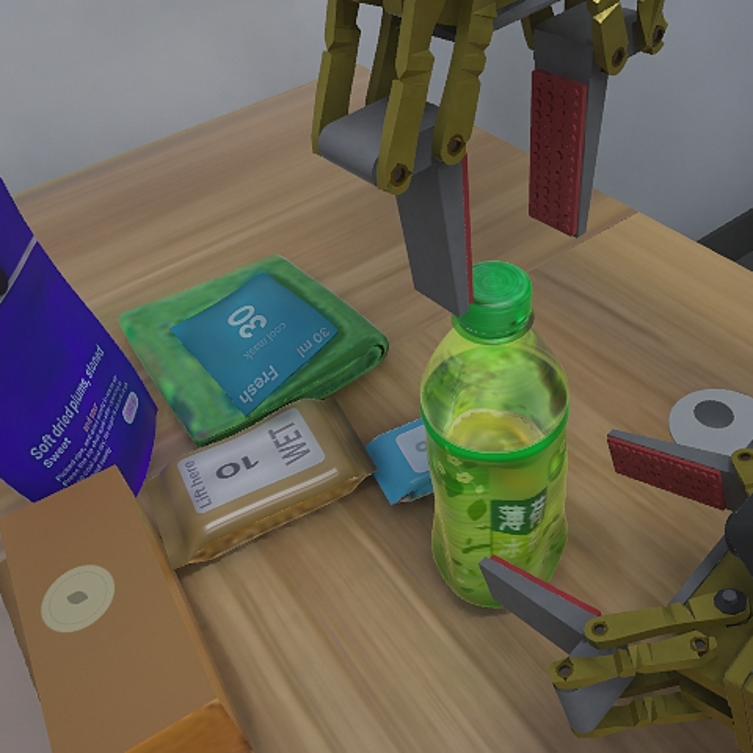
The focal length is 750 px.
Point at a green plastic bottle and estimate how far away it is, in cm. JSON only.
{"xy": [516, 392], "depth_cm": 29.0}
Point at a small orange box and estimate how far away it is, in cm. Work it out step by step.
Location: (132, 612)
Edge pixels: (34, 674), (189, 606)
Size in the image = sqrt((189 - 34)^2 + (674 - 606)^2) = 169 px
Physical size ≈ 8.1 cm
Depth = focal length * physical size / size in the image = 750 * 8.1 / 169 = 35.9 cm
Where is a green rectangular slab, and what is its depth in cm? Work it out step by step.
Location: (209, 413)
Edge pixels: (155, 383), (347, 304)
Size in the image = sqrt((347 - 155)^2 + (383 - 304)^2) = 208 px
Physical size ≈ 14.6 cm
Depth = focal length * physical size / size in the image = 750 * 14.6 / 208 = 52.6 cm
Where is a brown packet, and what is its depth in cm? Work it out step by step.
Location: (272, 491)
Edge pixels: (158, 525), (355, 431)
Size in the image = sqrt((355 - 158)^2 + (525 - 431)^2) = 218 px
Physical size ≈ 13.0 cm
Depth = focal length * physical size / size in the image = 750 * 13.0 / 218 = 44.7 cm
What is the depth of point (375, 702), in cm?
37.2
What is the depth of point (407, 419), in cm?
50.2
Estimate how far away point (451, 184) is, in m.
0.213
